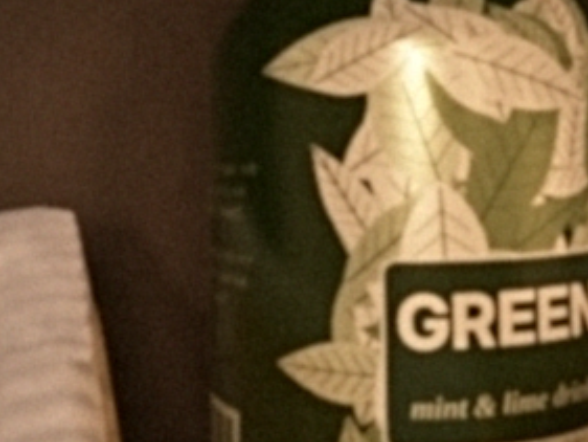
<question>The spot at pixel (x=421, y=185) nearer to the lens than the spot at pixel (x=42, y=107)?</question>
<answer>yes</answer>
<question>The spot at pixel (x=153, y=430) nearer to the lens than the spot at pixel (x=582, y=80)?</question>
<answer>no</answer>
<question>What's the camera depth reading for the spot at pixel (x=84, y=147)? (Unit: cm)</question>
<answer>Approximately 18.3 cm.</answer>
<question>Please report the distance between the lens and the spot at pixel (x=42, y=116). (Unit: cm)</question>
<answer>It's 18.3 cm away.</answer>
